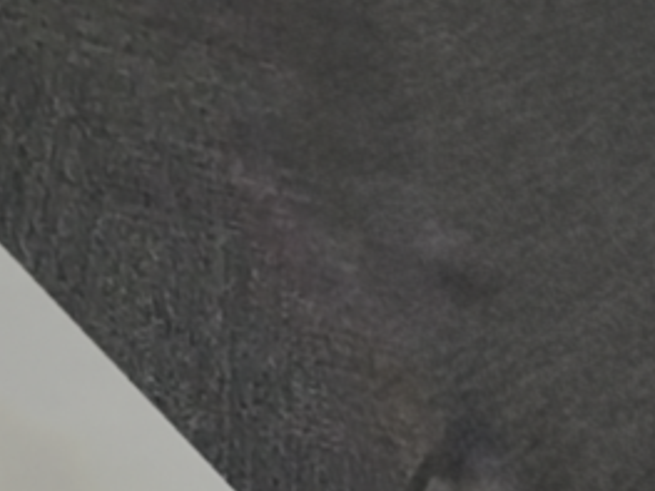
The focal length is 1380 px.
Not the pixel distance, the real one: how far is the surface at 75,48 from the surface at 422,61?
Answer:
0.53m
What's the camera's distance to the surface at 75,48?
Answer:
1.81m
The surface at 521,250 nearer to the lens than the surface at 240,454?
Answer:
Nope
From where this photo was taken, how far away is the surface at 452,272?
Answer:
1.80m
